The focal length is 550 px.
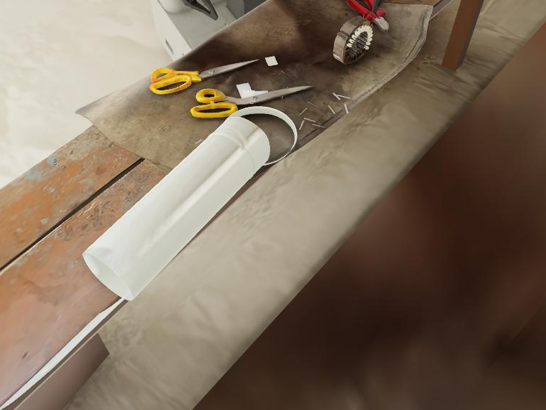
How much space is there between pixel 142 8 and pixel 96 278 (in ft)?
5.236

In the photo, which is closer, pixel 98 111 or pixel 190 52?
pixel 98 111

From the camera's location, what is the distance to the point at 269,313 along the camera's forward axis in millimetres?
1364

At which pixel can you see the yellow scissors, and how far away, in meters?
(231,103), 1.124 meters

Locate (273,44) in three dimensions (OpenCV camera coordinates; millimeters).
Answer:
(1, -372, 1268)

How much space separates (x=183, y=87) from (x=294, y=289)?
1.907 ft

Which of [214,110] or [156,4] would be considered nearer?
[214,110]

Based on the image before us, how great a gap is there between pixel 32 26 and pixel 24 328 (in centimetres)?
163.6

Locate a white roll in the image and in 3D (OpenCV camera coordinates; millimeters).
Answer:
(175, 204), at (-150, -1, 839)

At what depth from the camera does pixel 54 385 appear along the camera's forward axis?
1142 millimetres

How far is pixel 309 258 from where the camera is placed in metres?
1.465

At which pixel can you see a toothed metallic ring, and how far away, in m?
(341, 44), 1.157 m

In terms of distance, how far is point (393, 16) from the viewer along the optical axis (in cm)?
133.8

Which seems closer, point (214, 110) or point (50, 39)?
point (214, 110)

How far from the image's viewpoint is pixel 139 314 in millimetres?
1360

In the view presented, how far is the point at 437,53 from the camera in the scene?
201.7 cm

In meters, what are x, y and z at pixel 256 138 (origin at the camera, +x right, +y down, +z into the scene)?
(-0.029, -0.113, 0.931)

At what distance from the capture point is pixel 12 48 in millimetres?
2018

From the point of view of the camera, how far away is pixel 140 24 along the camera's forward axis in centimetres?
211.8

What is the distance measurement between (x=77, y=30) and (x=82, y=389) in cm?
141.0
